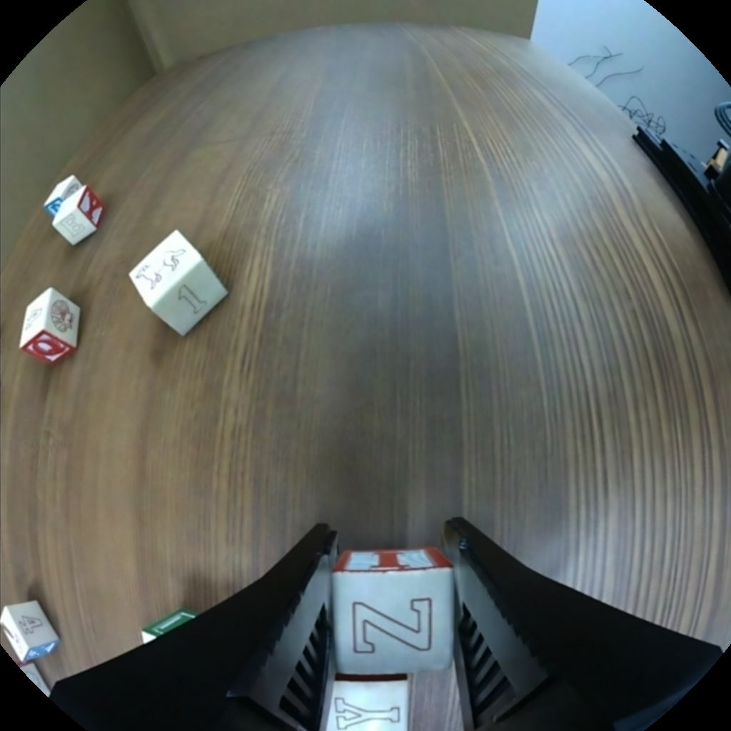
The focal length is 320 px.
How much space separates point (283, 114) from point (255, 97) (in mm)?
73

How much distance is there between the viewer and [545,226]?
5.81 inches

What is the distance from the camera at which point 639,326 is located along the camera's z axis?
12.6cm

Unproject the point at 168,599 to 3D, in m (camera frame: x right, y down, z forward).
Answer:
(-0.086, 0.102, 0.092)

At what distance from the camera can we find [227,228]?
0.154 meters

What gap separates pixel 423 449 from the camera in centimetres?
11.3

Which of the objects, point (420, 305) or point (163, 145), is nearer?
point (420, 305)

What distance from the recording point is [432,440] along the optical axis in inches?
4.47

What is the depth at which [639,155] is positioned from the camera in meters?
0.190

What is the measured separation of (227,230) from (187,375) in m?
0.084

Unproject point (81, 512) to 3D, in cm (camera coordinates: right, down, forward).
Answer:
(-14.7, 7.6, 10.4)

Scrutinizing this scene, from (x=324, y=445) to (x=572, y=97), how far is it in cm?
46.7

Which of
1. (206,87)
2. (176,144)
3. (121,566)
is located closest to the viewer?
(121,566)

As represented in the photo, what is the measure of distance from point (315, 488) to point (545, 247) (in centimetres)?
16.1

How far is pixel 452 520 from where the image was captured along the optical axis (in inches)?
3.02

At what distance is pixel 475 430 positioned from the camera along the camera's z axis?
11.4 cm

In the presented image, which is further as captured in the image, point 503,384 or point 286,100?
point 286,100
